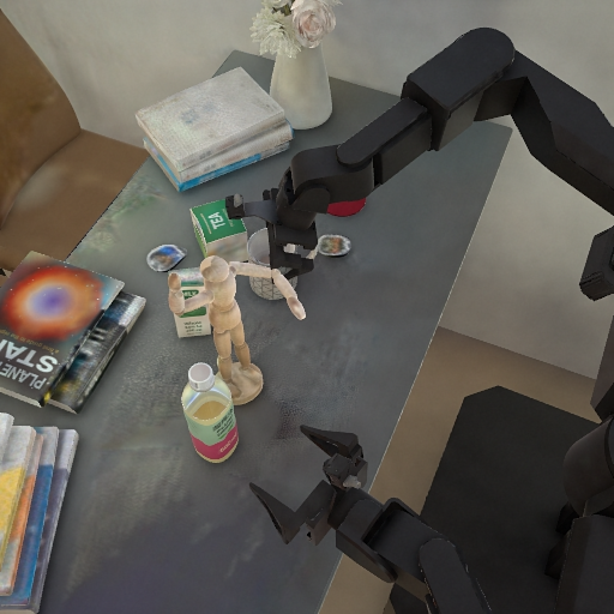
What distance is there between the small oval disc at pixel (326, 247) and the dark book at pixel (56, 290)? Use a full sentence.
The estimated distance from the dark book at pixel (56, 290) to the small oval disc at pixel (326, 247) is 446 millimetres.
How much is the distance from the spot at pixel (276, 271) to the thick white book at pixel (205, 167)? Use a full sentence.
The real-world distance between the spot at pixel (276, 271) and the thick white book at pixel (205, 167) is approximately 469 millimetres.
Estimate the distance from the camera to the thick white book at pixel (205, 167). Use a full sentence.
In camera coordinates, the thick white book at pixel (205, 167) has a depth of 1304 millimetres.
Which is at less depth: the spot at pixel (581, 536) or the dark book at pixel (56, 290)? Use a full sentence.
Between the spot at pixel (581, 536) and the dark book at pixel (56, 290), the one more in the foreground is the spot at pixel (581, 536).
